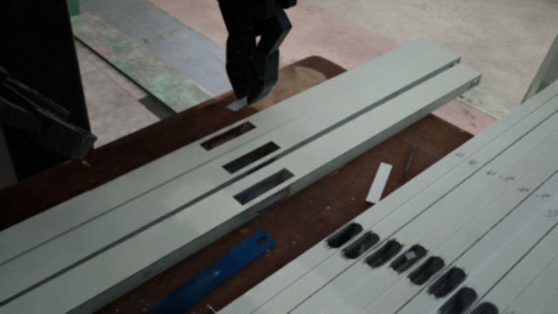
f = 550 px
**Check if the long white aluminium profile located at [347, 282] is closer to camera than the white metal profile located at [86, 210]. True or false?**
True

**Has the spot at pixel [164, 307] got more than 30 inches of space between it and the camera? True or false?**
False

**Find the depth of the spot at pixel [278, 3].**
23.2 inches

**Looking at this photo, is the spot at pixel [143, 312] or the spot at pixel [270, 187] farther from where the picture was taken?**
The spot at pixel [270, 187]

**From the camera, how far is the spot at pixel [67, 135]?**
19.8 inches

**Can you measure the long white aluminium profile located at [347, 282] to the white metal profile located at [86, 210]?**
10.7 inches

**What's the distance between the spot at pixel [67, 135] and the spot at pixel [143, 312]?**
6.8 inches

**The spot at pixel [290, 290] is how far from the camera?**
18.5 inches

